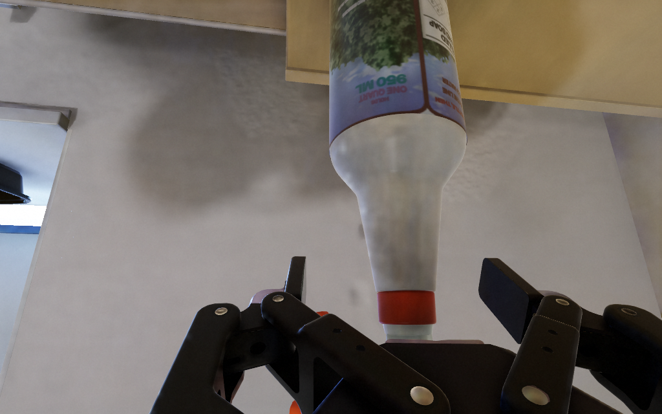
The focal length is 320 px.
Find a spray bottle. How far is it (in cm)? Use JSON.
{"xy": [401, 178], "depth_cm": 17.3}
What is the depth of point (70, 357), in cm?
31.2
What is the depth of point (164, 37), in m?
0.434
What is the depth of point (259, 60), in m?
0.450
